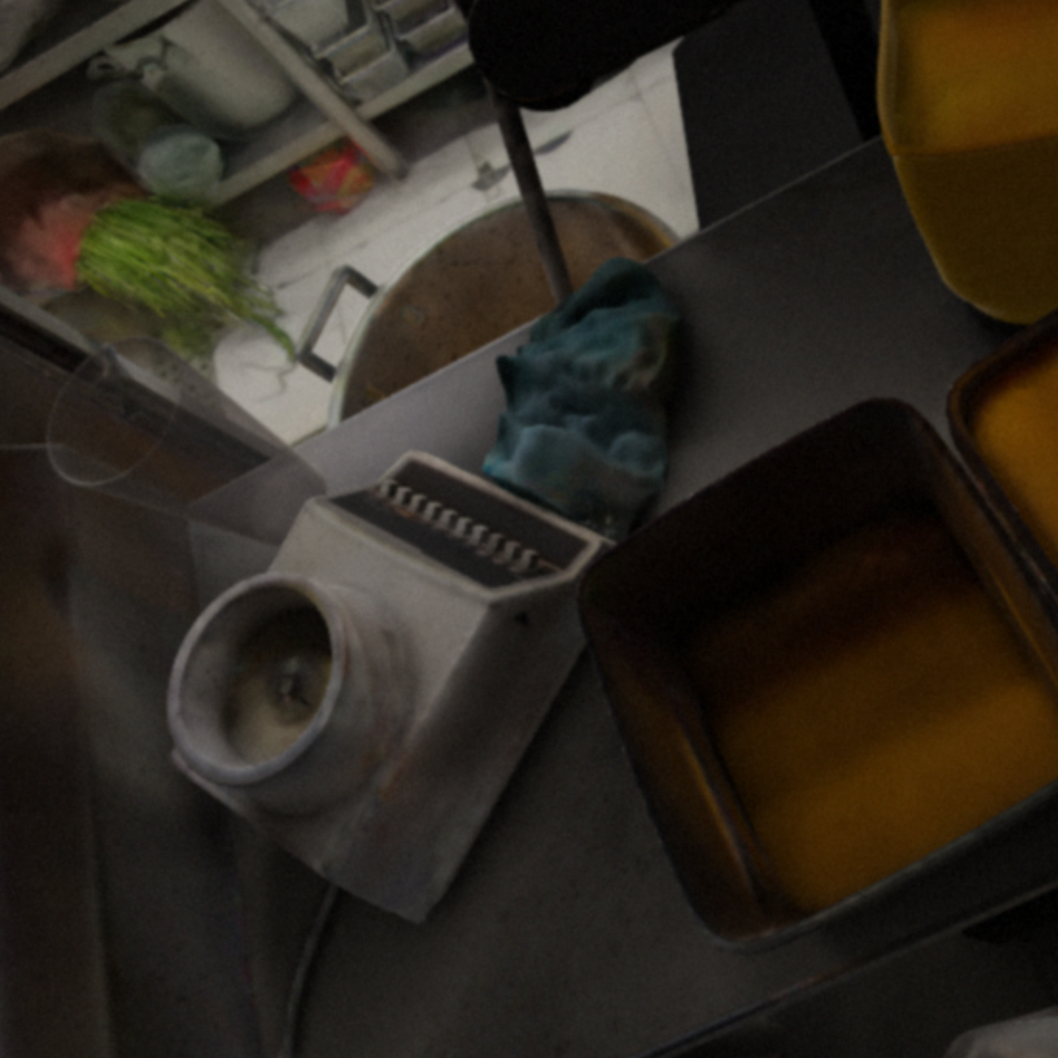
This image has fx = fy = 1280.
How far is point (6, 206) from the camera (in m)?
2.012
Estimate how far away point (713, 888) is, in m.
0.559
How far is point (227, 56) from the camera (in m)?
1.940
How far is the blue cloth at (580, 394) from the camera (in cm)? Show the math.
Actual size ≈ 10.0 cm
Opposite edges: (503, 385), (666, 405)
Size in the image = √((666 - 503)² + (405 - 385)²) = 164 px
Distance = focal length × actual size / size in the image = 1280 × 10.0 / 164 = 78.0 cm
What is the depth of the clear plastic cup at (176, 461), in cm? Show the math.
Actual size ≈ 7.7 cm
Opposite edges: (142, 504), (229, 397)
Size in the image = √((229 - 142)² + (504 - 397)²) = 138 px
Distance = focal length × actual size / size in the image = 1280 × 7.7 / 138 = 71.4 cm
